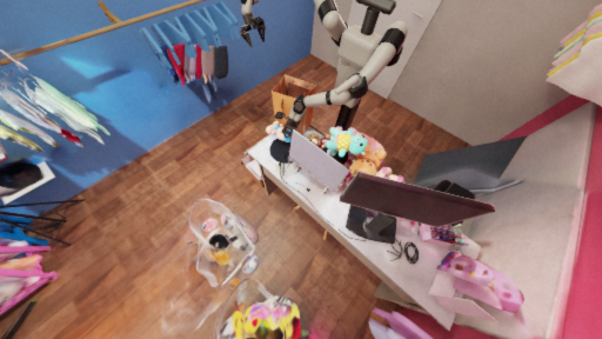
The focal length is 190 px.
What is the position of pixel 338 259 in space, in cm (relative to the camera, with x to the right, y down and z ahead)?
(32.2, 78.2, 161.9)

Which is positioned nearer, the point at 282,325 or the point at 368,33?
the point at 368,33

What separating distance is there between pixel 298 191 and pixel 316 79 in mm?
2260

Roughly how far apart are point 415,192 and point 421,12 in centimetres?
217.6

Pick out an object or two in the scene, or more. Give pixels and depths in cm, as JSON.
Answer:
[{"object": "black monitor", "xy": [439, 213], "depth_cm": 72.5}, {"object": "silver open laptop", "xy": [315, 163], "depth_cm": 92.5}, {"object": "blue hat plush bunny", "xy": [276, 130], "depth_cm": 119.2}, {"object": "pink open container", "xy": [485, 284], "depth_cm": 67.0}]

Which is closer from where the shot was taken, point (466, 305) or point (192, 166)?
point (466, 305)

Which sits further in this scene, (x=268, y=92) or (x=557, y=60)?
(x=268, y=92)

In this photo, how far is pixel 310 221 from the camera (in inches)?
69.40

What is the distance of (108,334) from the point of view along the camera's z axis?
4.298 feet

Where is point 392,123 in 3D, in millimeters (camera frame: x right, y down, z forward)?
(1192, -608, 2435)

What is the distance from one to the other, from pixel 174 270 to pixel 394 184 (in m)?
1.788

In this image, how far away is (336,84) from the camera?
1.164 meters

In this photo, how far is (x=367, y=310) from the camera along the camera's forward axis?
1456mm

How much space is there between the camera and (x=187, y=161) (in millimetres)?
2003

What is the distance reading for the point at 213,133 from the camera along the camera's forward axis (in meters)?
2.202

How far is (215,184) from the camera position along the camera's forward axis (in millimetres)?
1896

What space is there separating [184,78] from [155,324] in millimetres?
1893

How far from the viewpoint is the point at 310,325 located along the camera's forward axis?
54.84 inches
